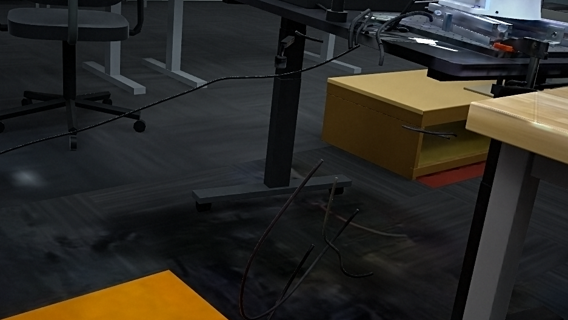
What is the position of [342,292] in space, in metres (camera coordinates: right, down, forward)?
(0.163, 0.368, 1.823)

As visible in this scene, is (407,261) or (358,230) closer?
(407,261)

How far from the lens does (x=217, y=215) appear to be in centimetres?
220.7

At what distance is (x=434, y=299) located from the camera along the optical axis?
1.84 metres

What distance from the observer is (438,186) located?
267.4 cm

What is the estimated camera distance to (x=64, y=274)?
176.8 cm

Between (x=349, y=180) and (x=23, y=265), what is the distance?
1182 mm

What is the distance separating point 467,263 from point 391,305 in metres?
0.37

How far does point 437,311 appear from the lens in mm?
1782

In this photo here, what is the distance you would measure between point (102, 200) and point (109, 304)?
25.41 inches

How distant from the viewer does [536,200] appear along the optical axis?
2.64m

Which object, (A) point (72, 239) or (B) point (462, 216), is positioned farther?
(B) point (462, 216)

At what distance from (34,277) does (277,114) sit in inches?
36.17

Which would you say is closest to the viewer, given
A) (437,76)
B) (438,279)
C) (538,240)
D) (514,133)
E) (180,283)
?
(514,133)

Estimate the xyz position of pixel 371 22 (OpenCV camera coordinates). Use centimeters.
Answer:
(20.1, -31.5, 151.3)

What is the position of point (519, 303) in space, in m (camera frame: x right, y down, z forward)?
(0.668, 0.406, 1.868)

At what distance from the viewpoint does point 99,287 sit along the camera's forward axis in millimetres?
1724

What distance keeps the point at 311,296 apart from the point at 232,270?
0.24 metres

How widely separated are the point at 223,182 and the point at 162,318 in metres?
0.92

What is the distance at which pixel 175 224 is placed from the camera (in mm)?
2112

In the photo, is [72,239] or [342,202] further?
[342,202]

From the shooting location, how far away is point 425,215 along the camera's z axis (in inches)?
94.05

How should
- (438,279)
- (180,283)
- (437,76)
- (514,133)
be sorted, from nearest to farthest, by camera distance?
(514,133) → (437,76) → (180,283) → (438,279)
